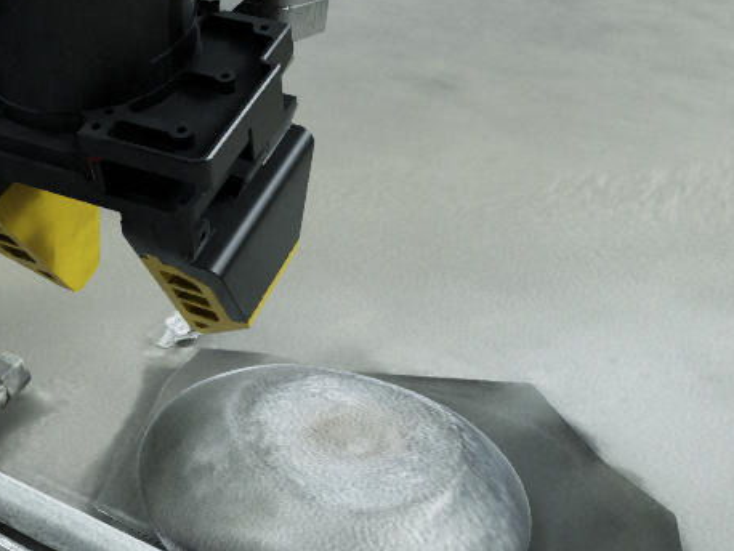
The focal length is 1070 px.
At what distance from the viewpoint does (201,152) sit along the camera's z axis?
0.806 ft

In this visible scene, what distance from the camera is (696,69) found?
1.60 m

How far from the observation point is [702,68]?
1610 millimetres

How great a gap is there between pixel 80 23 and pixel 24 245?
98mm

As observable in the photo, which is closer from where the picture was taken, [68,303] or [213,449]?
[213,449]

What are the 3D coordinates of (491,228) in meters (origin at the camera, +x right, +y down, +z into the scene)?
(0.117, -0.047, 1.032)

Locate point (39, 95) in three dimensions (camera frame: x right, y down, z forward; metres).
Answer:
(-0.079, -0.043, 0.247)

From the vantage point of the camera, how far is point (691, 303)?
944mm

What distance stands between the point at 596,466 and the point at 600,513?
1.79 inches

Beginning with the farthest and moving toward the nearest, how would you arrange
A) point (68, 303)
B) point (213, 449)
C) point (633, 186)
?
1. point (633, 186)
2. point (68, 303)
3. point (213, 449)

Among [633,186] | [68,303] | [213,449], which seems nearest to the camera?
[213,449]

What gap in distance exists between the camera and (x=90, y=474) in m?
0.66

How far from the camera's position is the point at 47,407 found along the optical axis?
0.71 meters

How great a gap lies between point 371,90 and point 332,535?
0.87m

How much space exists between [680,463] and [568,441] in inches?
2.86

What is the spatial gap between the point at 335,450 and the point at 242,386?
0.245 feet

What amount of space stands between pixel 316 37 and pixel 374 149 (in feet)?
1.44

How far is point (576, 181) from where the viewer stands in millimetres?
1159

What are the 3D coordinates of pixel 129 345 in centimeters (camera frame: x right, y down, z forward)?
(-17.5, 5.1, 78.2)

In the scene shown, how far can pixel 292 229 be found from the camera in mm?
311

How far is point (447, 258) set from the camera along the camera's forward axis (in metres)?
0.96

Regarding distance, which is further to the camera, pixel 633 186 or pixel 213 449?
pixel 633 186
